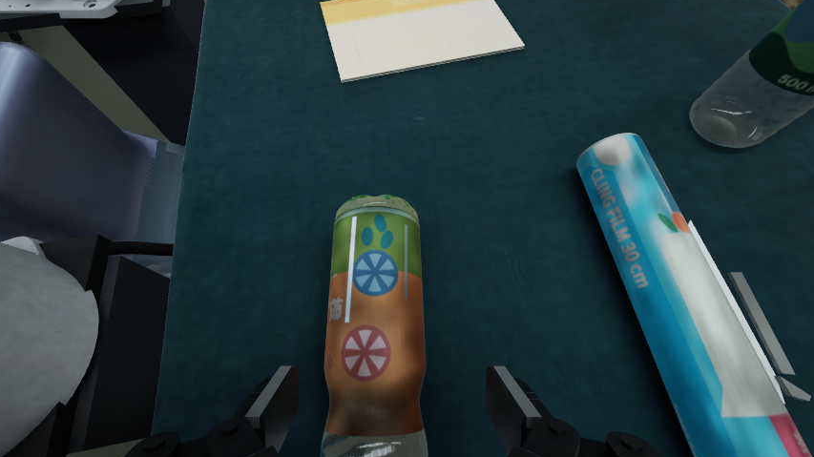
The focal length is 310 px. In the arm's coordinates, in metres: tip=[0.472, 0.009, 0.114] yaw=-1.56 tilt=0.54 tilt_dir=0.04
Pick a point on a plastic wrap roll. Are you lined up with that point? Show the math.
Plastic wrap roll: pixel (710, 327)
Going straight down, the gripper lands at: (392, 378)
Offset right in the image ≈ 0.184 m
Offset up in the image ≈ 0.028 m
Image right, in the arm's axes = (cos(yaw), sin(yaw)) = (cos(-1.56), sin(-1.56)) = (0.011, -1.000)
Image up, in the arm's axes = (-sin(yaw), cos(yaw)) = (1.000, 0.011)
Move = offset right × image right + offset up × image up = 0.184 × (0.011, -1.000) + 0.028 × (1.000, 0.011) = (0.030, -0.184) m
New position = tip + move = (0.472, 0.009) + (0.030, -0.184) = (0.502, -0.175) m
Length of the move = √(0.030² + (-0.184)²) = 0.186 m
Lined up (within 0.02 m)? 0.186 ≥ 0.02, so no
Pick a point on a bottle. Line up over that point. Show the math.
Bottle: pixel (370, 238)
Going straight down, the gripper lands at: (392, 378)
Offset right in the image ≈ -0.013 m
Offset up in the image ≈ 0.078 m
Image right, in the arm's axes = (cos(yaw), sin(yaw)) = (cos(-1.56), sin(-1.56)) = (0.011, -1.000)
Image up, in the arm's axes = (-sin(yaw), cos(yaw)) = (1.000, 0.011)
Move = offset right × image right + offset up × image up = -0.013 × (0.011, -1.000) + 0.078 × (1.000, 0.011) = (0.078, 0.014) m
New position = tip + move = (0.472, 0.009) + (0.078, 0.014) = (0.550, 0.023) m
Length of the move = √(0.078² + 0.014²) = 0.079 m
Already lined up (within 0.02 m)? 0.079 ≥ 0.02, so no
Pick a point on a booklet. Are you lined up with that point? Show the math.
Booklet: pixel (448, 26)
Going straight down, the gripper lands at: (392, 378)
Offset right in the image ≈ 0.066 m
Offset up in the image ≈ 0.387 m
Image right, in the arm's axes = (cos(yaw), sin(yaw)) = (cos(-1.56), sin(-1.56)) = (0.011, -1.000)
Image up, in the arm's axes = (-sin(yaw), cos(yaw)) = (1.000, 0.011)
Move = offset right × image right + offset up × image up = 0.066 × (0.011, -1.000) + 0.387 × (1.000, 0.011) = (0.388, -0.062) m
New position = tip + move = (0.472, 0.009) + (0.388, -0.062) = (0.860, -0.053) m
Length of the move = √(0.388² + (-0.062)²) = 0.393 m
Lined up (within 0.02 m)? 0.393 ≥ 0.02, so no
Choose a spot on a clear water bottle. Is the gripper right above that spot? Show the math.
Clear water bottle: pixel (765, 102)
Going straight down, the gripper lands at: (392, 378)
Offset right in the image ≈ 0.296 m
Offset up in the image ≈ 0.203 m
Image right, in the arm's axes = (cos(yaw), sin(yaw)) = (cos(-1.56), sin(-1.56)) = (0.011, -1.000)
Image up, in the arm's axes = (-sin(yaw), cos(yaw)) = (1.000, 0.011)
Move = offset right × image right + offset up × image up = 0.296 × (0.011, -1.000) + 0.203 × (1.000, 0.011) = (0.206, -0.294) m
New position = tip + move = (0.472, 0.009) + (0.206, -0.294) = (0.678, -0.285) m
Length of the move = √(0.206² + (-0.294)²) = 0.359 m
Lined up (within 0.02 m)? 0.359 ≥ 0.02, so no
